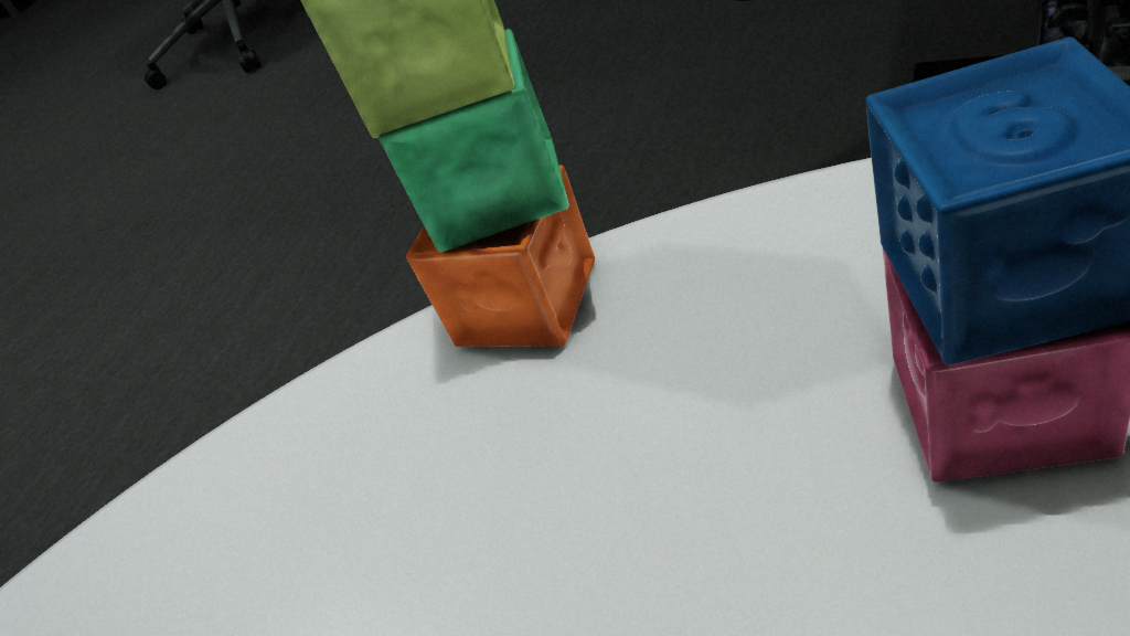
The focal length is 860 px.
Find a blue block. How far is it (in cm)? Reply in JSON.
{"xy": [1000, 235], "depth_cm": 20.4}
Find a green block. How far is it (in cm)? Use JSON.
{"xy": [476, 170], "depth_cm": 31.9}
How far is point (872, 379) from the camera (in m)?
0.30
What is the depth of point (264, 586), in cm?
31.8
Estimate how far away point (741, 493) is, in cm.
28.4
